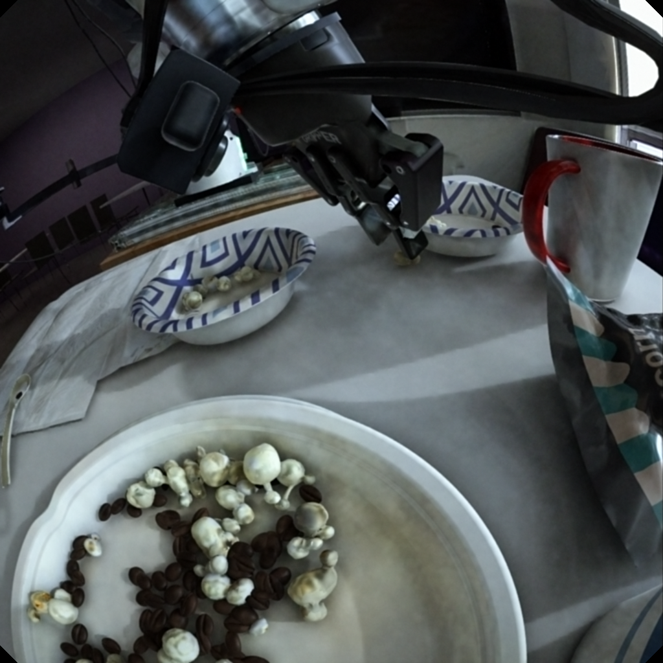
So is the popcorn at x=291, y=472 further from the camera than 84 mm, would you say? Write 1 for yes and 0 for no.
Answer:
1
Ranking the spot at pixel x=330, y=269 and the spot at pixel x=510, y=417 by distance from the camera, which comes out farther?
Answer:
the spot at pixel x=330, y=269
Which is further off, the folded white paper towel at x=61, y=393 or the spot at pixel x=493, y=36?
Answer:
the spot at pixel x=493, y=36
